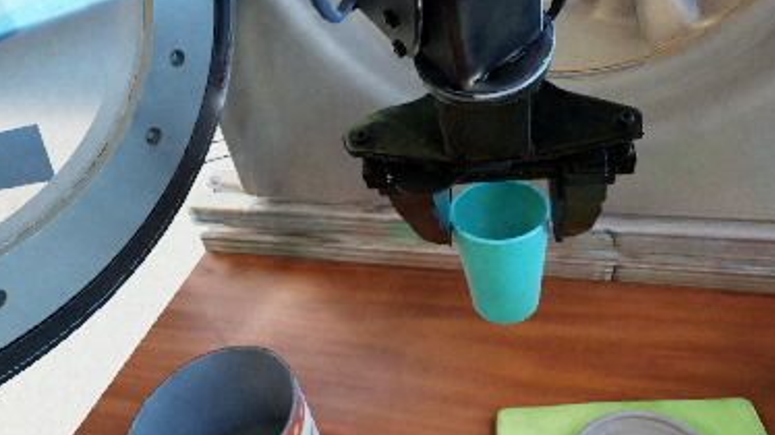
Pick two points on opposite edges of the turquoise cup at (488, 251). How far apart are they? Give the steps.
Actual size: about 3.5 cm
Edge pixels: (458, 251), (544, 251)
Apparent size = 544 - 458 = 86 px
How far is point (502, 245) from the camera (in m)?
0.234
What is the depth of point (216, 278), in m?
0.370
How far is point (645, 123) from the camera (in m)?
0.291
